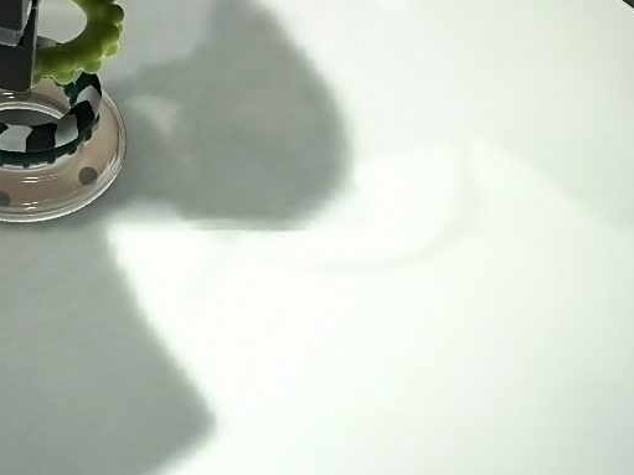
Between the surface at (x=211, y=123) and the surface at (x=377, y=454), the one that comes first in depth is the surface at (x=377, y=454).
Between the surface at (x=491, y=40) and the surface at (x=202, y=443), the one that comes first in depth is the surface at (x=202, y=443).
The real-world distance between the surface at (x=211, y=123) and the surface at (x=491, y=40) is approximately 16.4 centimeters.
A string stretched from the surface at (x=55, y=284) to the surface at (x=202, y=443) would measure 8.4 centimeters.
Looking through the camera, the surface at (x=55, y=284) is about 40.9 centimeters away.
